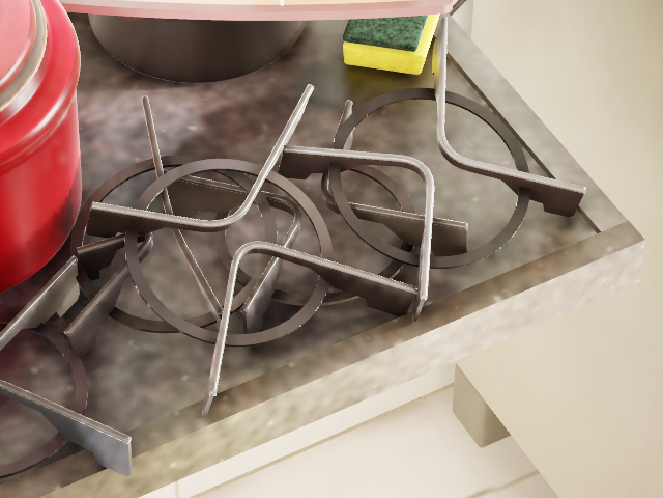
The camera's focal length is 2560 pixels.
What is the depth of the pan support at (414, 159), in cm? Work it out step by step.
Physical span ≈ 14.2 cm
Edge pixels: (367, 101), (492, 254)
Apparent span = √((492 − 367)² + (254 − 101)²) = 198 px
Depth = focal length × physical span ÷ apparent span = 2560 × 14.2 ÷ 198 = 183.6 cm
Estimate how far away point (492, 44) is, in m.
2.408
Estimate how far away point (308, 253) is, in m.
1.789
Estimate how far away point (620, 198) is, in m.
2.287
